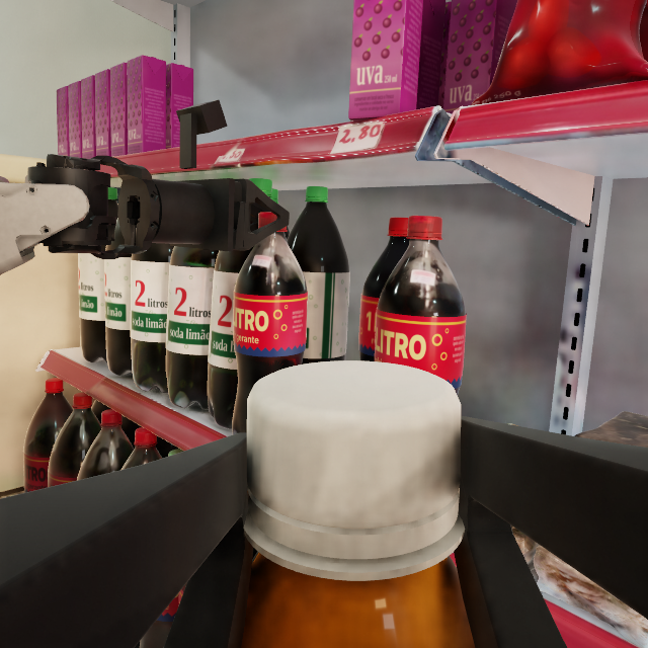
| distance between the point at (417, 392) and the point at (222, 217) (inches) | 18.4 |
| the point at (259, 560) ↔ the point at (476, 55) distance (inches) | 20.1 |
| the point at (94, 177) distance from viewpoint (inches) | 17.4 |
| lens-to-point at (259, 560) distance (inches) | 3.3 |
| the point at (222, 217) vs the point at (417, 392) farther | point at (222, 217) |
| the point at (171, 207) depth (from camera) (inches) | 19.4 |
